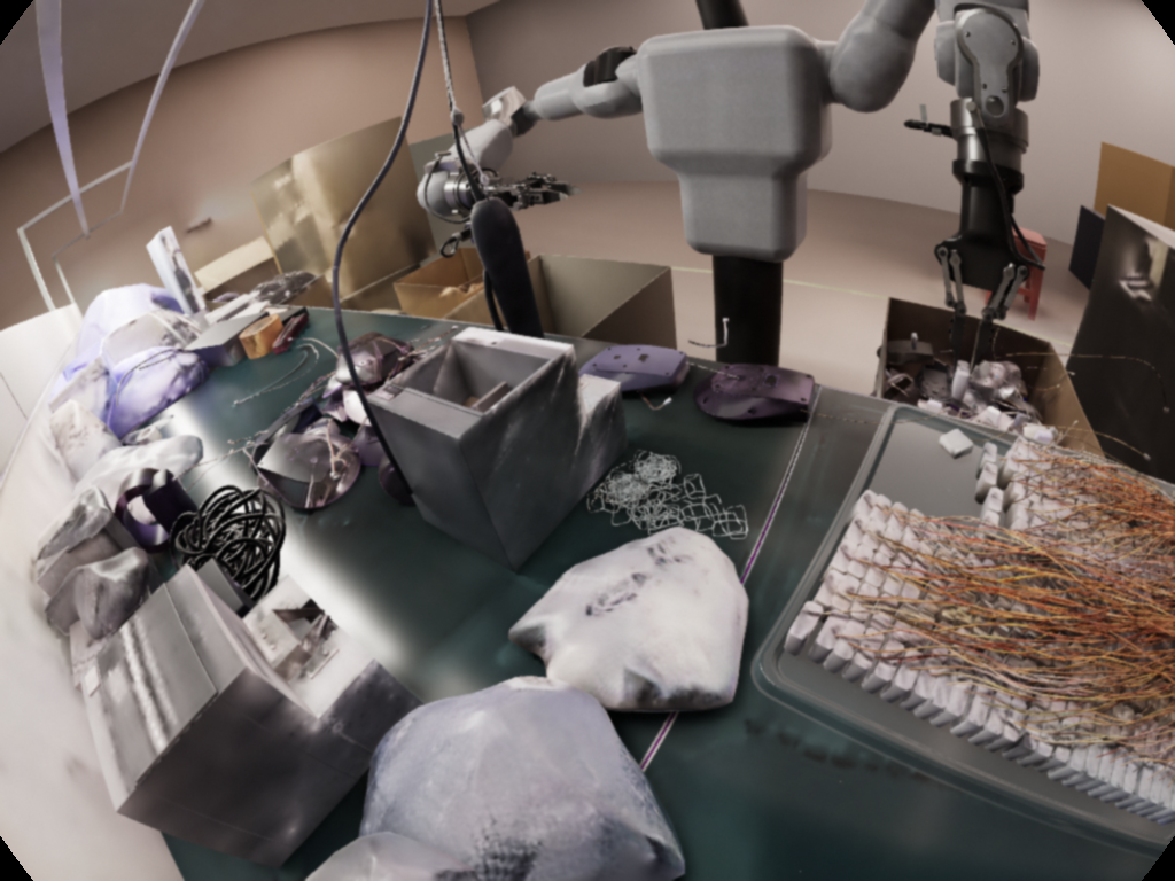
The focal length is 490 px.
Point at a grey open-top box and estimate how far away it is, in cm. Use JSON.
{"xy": [544, 429], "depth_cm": 37.7}
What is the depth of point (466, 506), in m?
0.365
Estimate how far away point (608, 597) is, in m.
0.319
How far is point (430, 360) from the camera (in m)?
0.413
